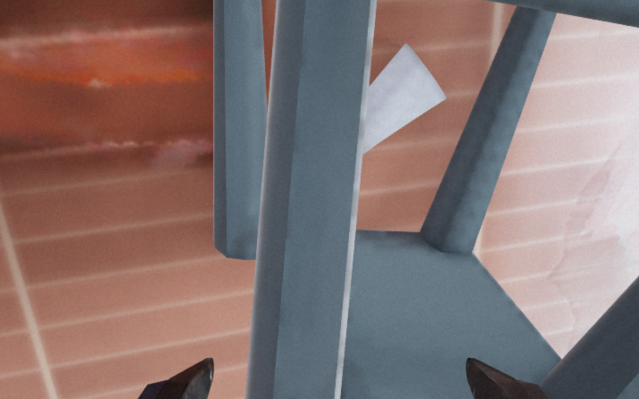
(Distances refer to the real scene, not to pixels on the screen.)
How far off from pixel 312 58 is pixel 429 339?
26.6cm

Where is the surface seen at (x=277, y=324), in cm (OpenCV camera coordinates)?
(-1.7, 4.9, 22.6)

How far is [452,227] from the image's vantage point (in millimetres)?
488

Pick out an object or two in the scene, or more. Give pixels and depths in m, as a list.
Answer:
- white curved sheet (417,90): 0.433 m

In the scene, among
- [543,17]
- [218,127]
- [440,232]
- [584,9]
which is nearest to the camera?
[584,9]

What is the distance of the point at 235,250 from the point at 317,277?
0.238 meters

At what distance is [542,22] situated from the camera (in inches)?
17.51

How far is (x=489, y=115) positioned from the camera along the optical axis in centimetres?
46.5

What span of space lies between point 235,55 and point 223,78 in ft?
0.057

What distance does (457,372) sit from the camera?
0.360 metres

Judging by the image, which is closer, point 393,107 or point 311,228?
point 311,228

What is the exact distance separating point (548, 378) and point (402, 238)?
0.179m

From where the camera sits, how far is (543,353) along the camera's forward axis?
1.294 feet

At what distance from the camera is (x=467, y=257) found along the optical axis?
49.4cm

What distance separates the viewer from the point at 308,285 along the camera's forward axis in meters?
0.215

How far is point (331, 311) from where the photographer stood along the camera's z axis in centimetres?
22.6

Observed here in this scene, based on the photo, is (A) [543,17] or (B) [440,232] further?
(B) [440,232]

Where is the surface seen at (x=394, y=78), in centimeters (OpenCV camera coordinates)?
(5.6, -9.1, 43.2)
